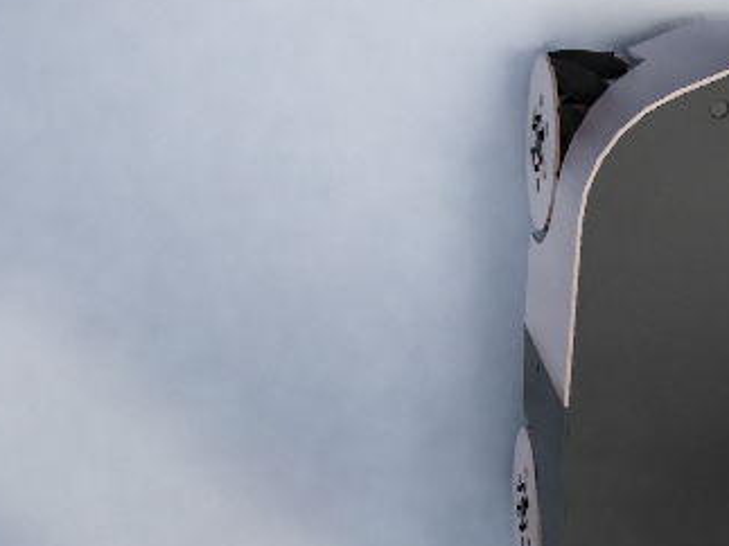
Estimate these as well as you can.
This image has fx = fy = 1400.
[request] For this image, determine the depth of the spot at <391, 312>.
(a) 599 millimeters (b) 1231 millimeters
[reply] b
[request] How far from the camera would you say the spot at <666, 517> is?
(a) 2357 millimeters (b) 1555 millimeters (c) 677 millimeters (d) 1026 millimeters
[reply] d
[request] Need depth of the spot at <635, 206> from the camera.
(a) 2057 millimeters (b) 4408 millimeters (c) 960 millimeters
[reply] c
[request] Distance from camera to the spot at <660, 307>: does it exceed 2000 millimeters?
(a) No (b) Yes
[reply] a
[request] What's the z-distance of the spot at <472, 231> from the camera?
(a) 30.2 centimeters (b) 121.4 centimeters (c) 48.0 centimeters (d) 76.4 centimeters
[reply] b
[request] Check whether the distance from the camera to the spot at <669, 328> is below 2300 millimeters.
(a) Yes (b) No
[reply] a
